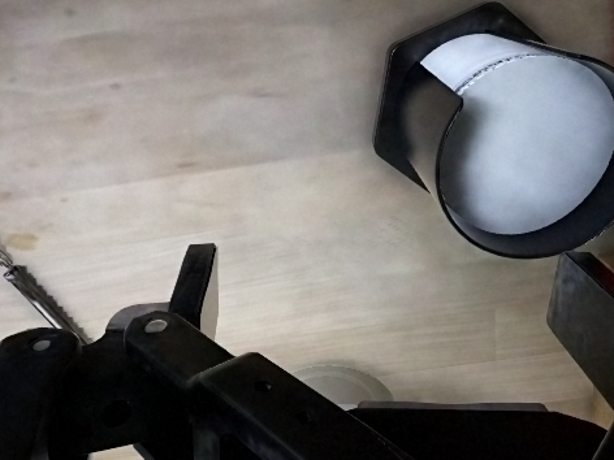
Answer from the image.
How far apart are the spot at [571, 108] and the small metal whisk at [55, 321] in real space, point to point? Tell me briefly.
~25 cm
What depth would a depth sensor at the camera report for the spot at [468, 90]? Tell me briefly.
Roughly 21 cm.
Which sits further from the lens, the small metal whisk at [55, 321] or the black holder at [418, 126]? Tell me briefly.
I think the small metal whisk.
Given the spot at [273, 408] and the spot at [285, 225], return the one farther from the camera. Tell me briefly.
The spot at [285, 225] lies farther out.
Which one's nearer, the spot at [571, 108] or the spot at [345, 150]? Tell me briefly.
Should be the spot at [571, 108].
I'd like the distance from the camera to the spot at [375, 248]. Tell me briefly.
That's 31 cm.
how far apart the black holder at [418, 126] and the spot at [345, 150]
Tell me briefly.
It's about 6 cm.
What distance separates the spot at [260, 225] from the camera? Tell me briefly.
About 30 cm from the camera.
